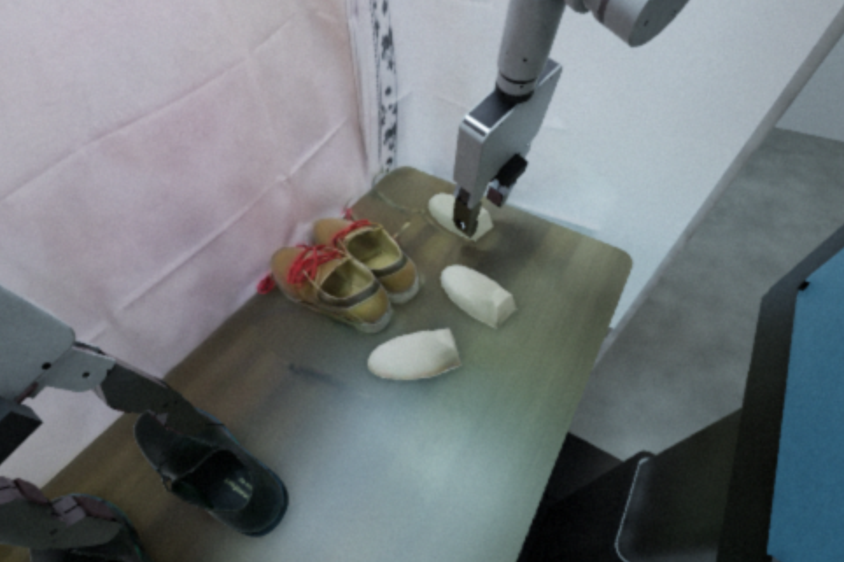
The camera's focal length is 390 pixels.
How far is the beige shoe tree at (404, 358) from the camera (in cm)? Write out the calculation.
Actual span ≈ 14.8 cm
Opposite edges: (367, 367), (456, 347)
Span in pixels = √((456 − 367)² + (367 − 347)²) = 91 px
Distance = focal length × actual span ÷ span in pixels = 390 × 14.8 ÷ 91 = 63.4 cm
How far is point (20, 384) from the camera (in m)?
0.271
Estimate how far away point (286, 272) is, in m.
0.709
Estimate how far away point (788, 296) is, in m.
0.304
